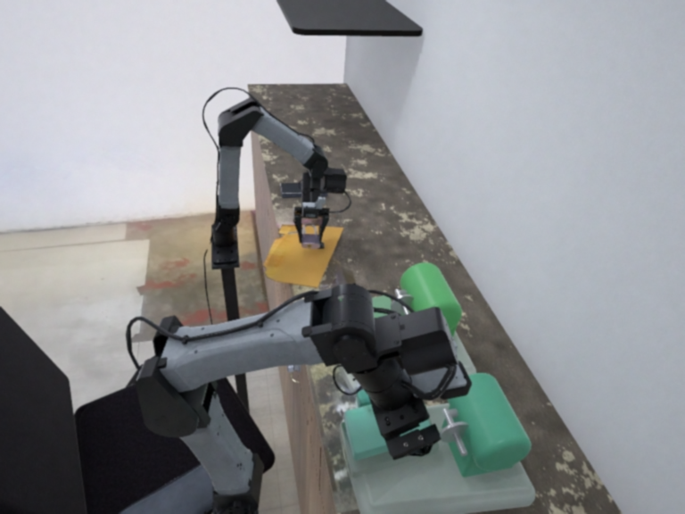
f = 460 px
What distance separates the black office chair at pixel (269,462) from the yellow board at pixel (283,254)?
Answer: ~61.2 cm
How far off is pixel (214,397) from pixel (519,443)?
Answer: ~51.7 cm
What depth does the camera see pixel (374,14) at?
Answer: ~174.7 cm
